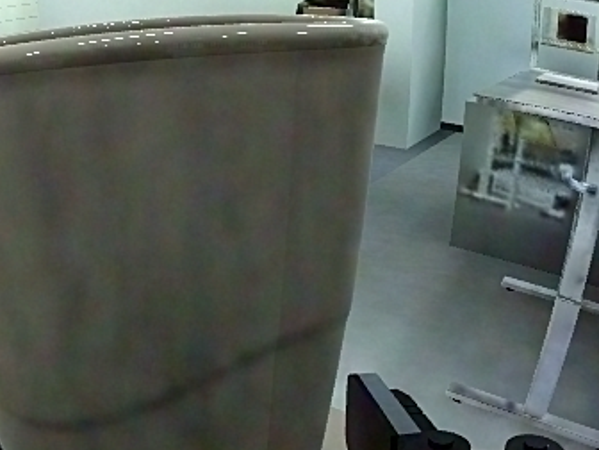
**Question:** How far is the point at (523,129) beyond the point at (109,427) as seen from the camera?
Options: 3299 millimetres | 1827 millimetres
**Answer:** 1827 millimetres

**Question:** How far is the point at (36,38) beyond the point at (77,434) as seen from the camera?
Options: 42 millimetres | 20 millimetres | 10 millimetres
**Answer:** 42 millimetres

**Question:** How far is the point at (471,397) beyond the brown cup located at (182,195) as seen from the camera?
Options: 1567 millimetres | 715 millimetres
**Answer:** 1567 millimetres

